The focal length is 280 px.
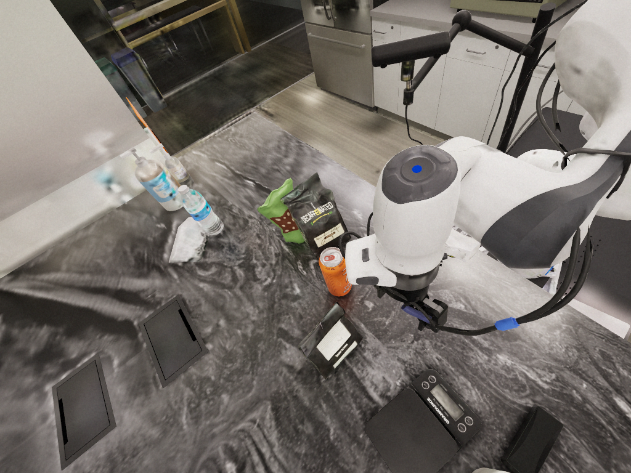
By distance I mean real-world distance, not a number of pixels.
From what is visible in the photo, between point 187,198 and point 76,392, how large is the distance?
59.3cm

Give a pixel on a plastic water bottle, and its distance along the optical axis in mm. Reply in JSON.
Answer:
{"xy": [209, 225], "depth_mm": 944}

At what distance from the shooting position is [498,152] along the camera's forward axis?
0.312 metres

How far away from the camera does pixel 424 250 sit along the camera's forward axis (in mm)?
305

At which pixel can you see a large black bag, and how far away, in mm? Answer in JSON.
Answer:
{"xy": [317, 219], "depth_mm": 779}

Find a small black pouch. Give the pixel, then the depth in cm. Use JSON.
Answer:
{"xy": [339, 332], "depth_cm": 64.0}

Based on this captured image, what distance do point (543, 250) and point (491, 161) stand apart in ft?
0.336

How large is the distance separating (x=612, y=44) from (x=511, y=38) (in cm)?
58.9

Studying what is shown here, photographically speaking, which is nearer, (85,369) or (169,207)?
(85,369)

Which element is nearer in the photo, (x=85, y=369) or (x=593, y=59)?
(x=593, y=59)

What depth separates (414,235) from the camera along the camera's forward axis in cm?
28.6

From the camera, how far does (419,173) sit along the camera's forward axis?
10.68 inches

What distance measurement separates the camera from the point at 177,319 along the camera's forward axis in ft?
2.681

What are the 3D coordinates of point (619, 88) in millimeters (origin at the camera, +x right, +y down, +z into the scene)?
(307, -150, 286)

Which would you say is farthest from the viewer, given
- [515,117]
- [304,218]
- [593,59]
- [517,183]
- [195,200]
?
[515,117]

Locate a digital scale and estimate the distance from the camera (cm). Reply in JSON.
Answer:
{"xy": [411, 431], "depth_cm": 54.3}

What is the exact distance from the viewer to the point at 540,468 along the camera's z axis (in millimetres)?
480

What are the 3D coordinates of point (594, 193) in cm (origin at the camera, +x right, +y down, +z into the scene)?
(25.5, -4.0, 25.8)

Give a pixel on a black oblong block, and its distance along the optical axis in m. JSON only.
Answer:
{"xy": [547, 432], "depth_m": 0.506}

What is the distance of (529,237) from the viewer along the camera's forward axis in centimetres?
26.5

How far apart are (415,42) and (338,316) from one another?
644 millimetres

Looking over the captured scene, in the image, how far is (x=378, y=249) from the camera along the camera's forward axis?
0.366 metres
